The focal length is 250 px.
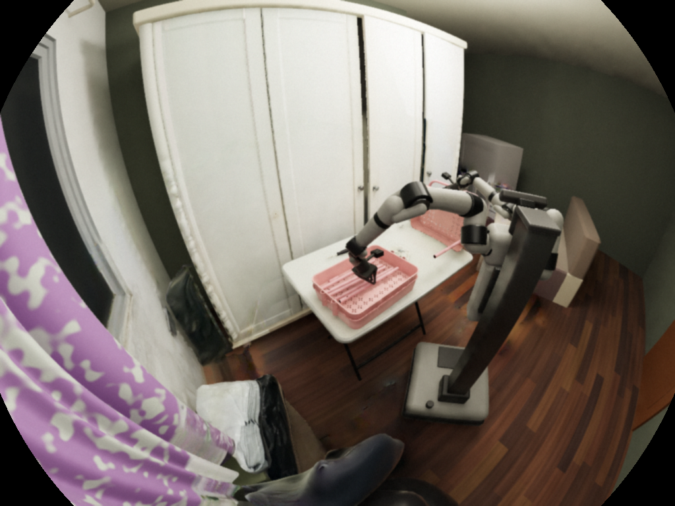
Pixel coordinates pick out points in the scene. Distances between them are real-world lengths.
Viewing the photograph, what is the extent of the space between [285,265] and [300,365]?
0.716 m

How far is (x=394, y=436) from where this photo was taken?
110.8 centimetres

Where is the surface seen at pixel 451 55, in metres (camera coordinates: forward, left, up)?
(1.399, -0.890, 1.550)

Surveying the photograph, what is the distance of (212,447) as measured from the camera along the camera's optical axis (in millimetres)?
478

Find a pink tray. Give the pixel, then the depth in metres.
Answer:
[360,321], 0.929 metres

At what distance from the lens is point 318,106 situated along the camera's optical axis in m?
1.155

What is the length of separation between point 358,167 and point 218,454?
1.546 m

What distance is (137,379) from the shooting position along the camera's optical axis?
0.996ft

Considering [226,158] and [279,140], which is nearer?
[226,158]

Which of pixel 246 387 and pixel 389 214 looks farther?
pixel 246 387

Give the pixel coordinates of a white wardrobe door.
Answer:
(196,91)

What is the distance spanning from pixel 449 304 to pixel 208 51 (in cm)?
227.9

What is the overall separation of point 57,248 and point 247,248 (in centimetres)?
97.7

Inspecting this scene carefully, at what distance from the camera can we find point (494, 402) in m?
1.159

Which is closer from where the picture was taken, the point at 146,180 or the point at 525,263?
the point at 525,263

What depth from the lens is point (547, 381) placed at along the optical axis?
45.74 inches

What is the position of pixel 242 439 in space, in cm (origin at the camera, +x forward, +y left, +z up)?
(65.0, 32.4, -63.4)

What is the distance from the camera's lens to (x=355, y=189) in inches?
60.85

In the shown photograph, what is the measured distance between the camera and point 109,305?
0.646 m
